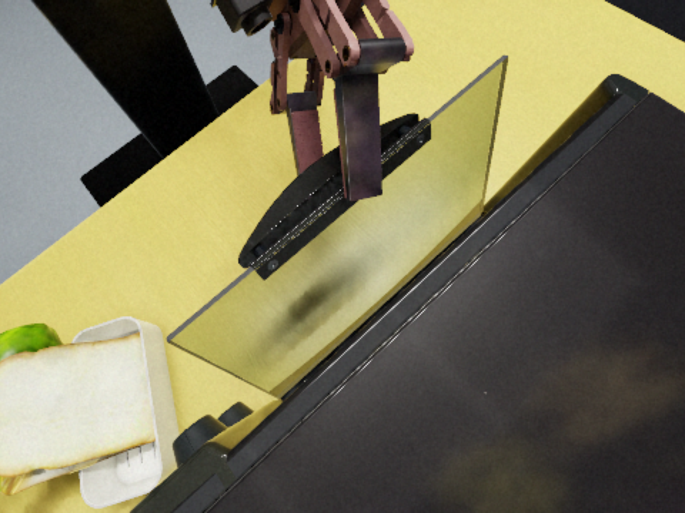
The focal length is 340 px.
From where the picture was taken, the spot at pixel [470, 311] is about 16.8 cm away.
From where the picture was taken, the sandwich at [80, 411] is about 26.1 cm away.
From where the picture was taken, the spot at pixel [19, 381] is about 23.7 cm away.
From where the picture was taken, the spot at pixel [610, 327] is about 16.7 cm away.
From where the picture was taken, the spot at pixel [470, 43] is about 48.7 cm away.
